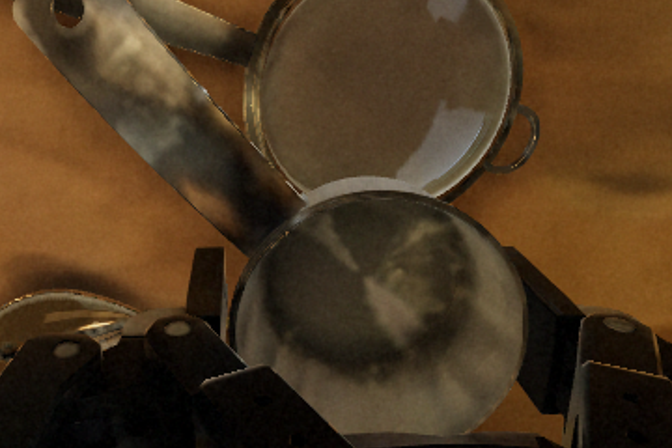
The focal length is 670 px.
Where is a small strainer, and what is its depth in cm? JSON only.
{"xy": [424, 112], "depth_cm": 15.4}
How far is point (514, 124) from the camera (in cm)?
18.5
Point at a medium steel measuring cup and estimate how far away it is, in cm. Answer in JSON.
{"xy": [452, 323], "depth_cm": 16.9}
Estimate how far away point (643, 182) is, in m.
0.196
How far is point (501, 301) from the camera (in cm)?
14.6
